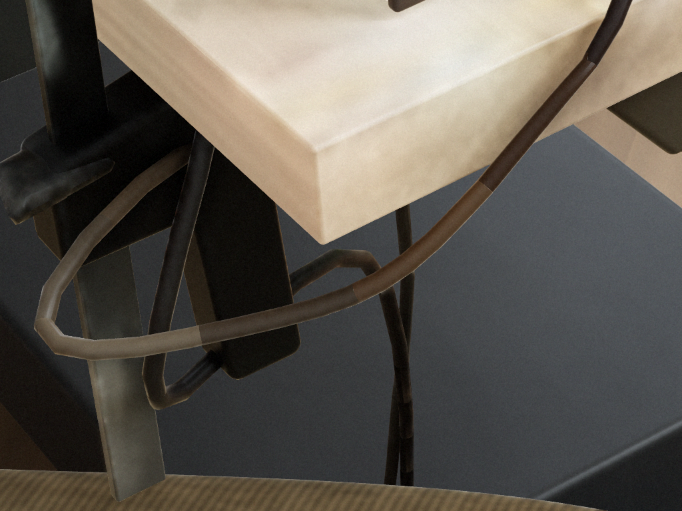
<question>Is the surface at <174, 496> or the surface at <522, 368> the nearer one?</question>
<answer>surface at <174, 496></answer>
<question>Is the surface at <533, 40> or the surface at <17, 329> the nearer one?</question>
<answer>surface at <533, 40></answer>
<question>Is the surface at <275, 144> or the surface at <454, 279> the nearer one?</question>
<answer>surface at <275, 144></answer>
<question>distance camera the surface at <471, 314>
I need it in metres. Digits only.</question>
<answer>1.34</answer>
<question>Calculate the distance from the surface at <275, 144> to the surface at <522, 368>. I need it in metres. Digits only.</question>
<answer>0.70</answer>
